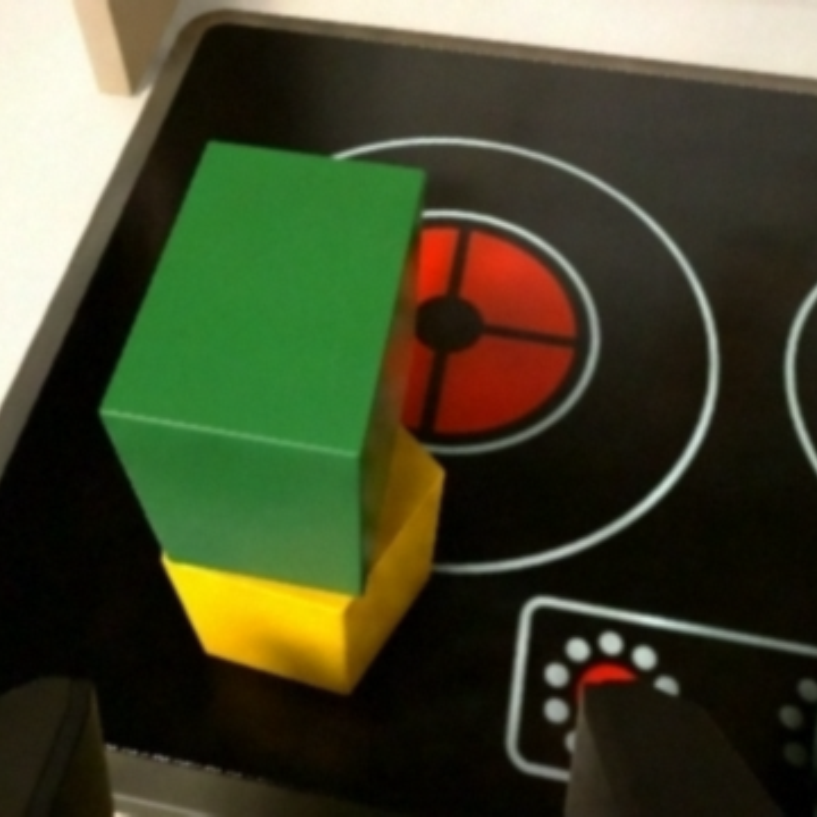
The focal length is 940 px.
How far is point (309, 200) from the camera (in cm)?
10.5
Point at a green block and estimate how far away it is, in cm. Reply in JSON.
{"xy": [325, 296], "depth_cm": 9.8}
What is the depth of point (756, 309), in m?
0.191
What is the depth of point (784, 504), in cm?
16.8
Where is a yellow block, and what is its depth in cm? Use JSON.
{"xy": [253, 622], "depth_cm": 13.2}
